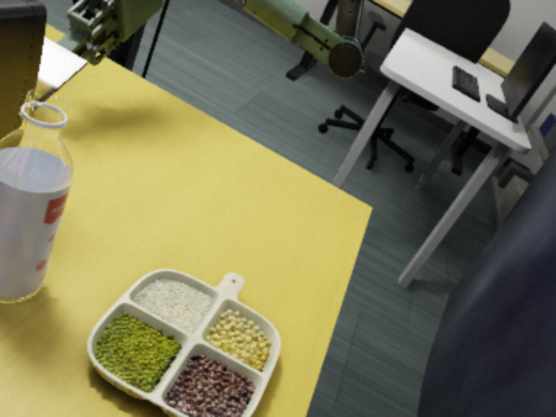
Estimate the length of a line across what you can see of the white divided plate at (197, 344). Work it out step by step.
True size ≈ 16.2 cm
Edges: (119, 300), (269, 380)
Size in pixels = sqrt((269 - 119)^2 + (380 - 300)^2) = 170 px
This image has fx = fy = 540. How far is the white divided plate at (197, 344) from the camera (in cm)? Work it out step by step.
Distance = focal length * true size / size in pixels = 540 * 16.2 / 170 = 51.5 cm
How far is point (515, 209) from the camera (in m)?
2.107
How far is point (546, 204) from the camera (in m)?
1.701
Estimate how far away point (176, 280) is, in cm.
58.5
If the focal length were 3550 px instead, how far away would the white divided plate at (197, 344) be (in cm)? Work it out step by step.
Distance = focal length * true size / size in pixels = 3550 * 16.2 / 170 = 338.3 cm
